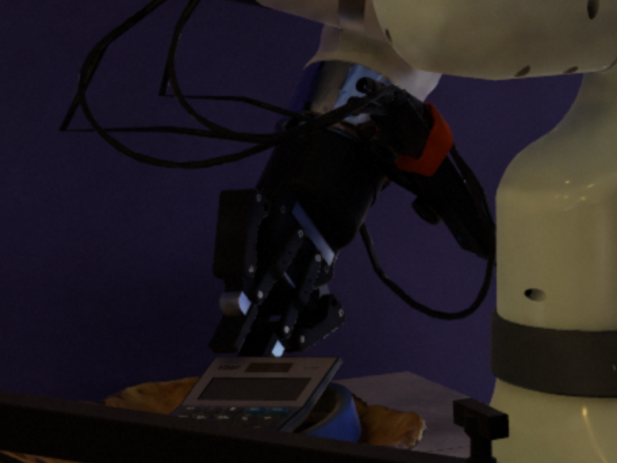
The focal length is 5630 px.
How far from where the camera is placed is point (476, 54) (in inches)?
122.19

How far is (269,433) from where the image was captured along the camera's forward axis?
237.3cm

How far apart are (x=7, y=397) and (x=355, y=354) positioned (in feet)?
5.147

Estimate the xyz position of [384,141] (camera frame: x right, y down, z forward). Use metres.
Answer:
(0.050, -0.059, 3.704)

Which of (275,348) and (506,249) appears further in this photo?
(275,348)

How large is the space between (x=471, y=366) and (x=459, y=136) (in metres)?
0.170

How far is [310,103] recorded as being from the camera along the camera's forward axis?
377.0 cm

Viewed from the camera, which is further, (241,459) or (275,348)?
(275,348)

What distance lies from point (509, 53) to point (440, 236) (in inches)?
36.43

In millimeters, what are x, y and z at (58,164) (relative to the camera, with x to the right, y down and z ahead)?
(-172, -46, 3871)

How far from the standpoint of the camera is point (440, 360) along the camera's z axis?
13.266 ft

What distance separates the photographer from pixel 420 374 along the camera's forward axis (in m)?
4.037

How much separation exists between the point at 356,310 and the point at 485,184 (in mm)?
133

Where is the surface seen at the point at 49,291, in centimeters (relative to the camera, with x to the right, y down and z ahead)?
(-17.9, 4.1, 388.5)

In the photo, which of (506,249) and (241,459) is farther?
(506,249)

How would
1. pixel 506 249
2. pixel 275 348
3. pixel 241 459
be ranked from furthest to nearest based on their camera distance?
pixel 275 348 → pixel 506 249 → pixel 241 459

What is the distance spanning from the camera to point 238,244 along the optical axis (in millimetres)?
3693

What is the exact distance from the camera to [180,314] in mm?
3937

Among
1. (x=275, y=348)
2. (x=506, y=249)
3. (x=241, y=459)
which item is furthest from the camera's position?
(x=275, y=348)

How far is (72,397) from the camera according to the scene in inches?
153.84

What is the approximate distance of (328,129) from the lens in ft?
12.338

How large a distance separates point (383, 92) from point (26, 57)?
300 millimetres

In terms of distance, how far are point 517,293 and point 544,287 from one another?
2.1 centimetres
